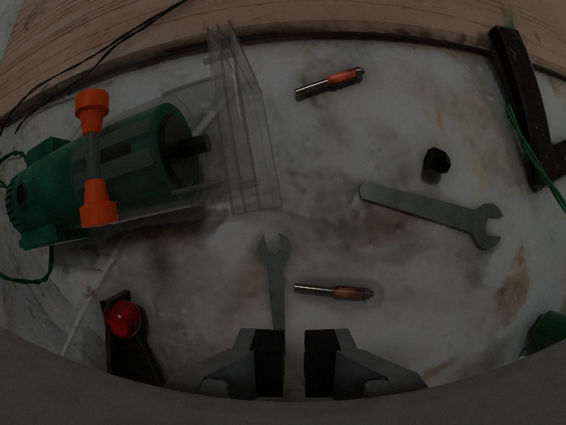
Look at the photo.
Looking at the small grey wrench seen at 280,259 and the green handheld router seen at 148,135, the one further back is the small grey wrench.
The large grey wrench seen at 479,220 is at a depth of 7.3 inches.
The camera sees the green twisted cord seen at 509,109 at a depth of 7.1 inches.
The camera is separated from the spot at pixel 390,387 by 1.8 inches.
